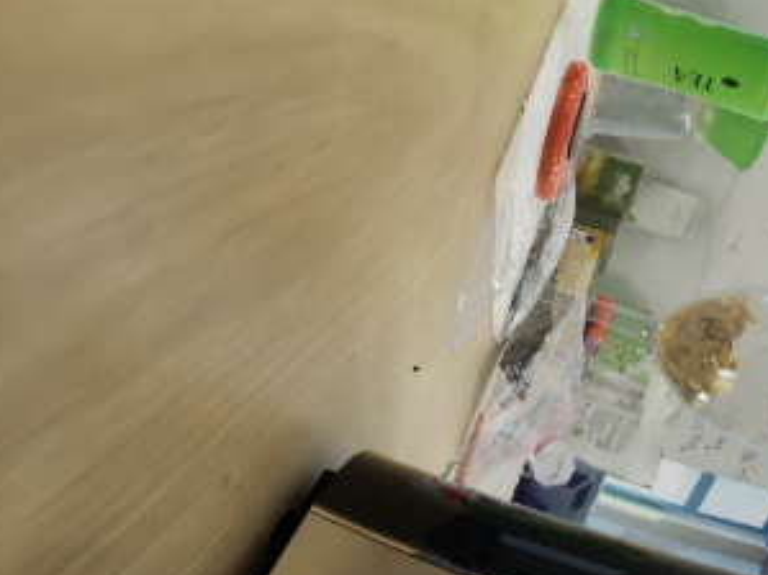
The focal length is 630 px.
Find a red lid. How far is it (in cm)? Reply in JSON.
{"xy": [566, 98], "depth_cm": 35.3}
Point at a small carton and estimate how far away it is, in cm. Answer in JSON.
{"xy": [615, 191], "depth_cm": 69.9}
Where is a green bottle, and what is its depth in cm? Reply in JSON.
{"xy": [715, 47], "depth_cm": 41.9}
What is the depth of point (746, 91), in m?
0.419
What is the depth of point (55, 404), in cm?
6.5
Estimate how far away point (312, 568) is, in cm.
12.0
